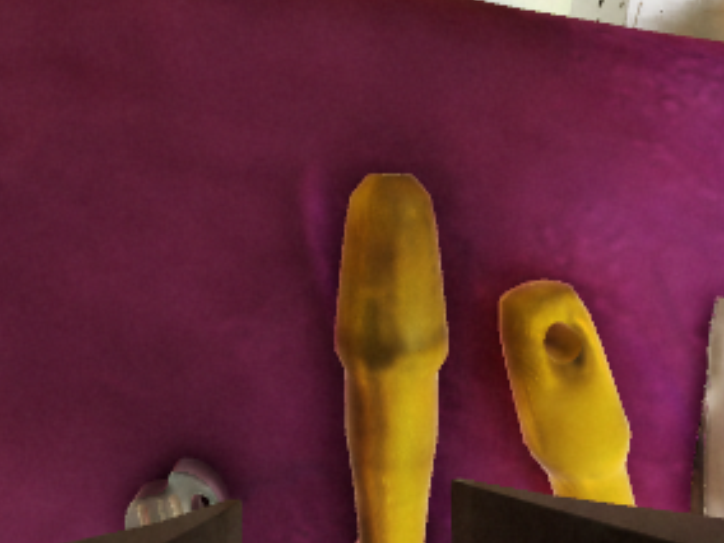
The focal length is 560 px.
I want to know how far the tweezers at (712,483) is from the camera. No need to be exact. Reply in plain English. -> Maybe 16 cm.
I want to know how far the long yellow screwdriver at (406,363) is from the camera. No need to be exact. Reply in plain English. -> Maybe 13 cm.
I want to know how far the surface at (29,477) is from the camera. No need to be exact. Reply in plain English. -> Maybe 15 cm.
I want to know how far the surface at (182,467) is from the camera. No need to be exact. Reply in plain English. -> Maybe 15 cm.
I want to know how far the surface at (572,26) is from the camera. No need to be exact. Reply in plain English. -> Maybe 15 cm.
